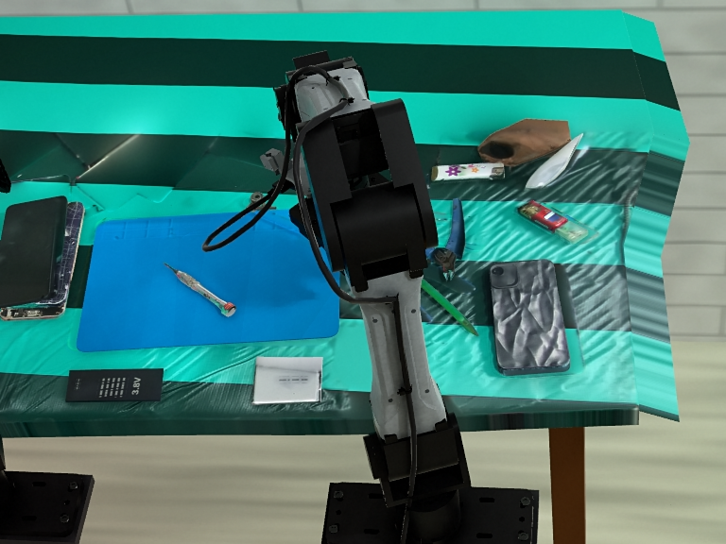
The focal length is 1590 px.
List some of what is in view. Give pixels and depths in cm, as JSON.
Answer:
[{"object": "black phone battery", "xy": [120, 380], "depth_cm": 172.7}, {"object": "phone housing", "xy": [60, 312], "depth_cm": 179.7}, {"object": "silver battery", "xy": [279, 386], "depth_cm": 169.8}, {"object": "red capped silver screwdriver", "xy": [225, 308], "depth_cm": 176.4}]

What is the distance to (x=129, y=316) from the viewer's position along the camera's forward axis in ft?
5.856

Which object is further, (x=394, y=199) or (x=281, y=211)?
(x=281, y=211)

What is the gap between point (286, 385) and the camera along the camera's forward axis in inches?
66.82

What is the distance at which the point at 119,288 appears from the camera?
5.949ft

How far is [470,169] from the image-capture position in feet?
6.120

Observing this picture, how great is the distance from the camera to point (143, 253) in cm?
184.3

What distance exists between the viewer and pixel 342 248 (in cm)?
130.4

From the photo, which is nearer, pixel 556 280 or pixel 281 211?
pixel 556 280

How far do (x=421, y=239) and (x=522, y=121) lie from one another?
61.9 centimetres

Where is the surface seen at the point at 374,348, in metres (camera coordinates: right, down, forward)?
(0.010, 0.066, 1.378)

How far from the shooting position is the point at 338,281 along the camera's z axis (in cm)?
178.3

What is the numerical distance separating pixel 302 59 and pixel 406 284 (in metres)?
0.371

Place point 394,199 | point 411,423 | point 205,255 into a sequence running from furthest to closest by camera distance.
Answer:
point 205,255, point 411,423, point 394,199

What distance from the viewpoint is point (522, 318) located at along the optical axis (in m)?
1.710

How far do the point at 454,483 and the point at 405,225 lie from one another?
31.4 cm

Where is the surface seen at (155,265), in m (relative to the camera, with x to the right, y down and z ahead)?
(-0.238, -0.007, 1.829)

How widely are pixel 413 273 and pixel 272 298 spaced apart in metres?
0.476
